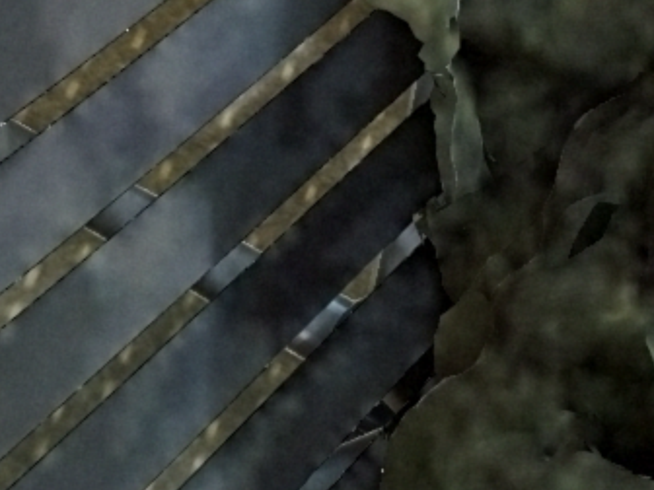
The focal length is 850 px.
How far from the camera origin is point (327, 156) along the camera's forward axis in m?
0.211

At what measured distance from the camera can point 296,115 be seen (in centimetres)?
20.9

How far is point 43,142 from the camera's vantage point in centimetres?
18.8

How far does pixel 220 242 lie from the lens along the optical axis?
0.201m

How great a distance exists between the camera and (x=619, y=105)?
18.2 cm

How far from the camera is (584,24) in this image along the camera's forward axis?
7.57 inches

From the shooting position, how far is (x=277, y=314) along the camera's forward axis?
0.664 feet

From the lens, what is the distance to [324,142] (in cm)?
21.1

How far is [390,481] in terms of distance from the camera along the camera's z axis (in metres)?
0.164
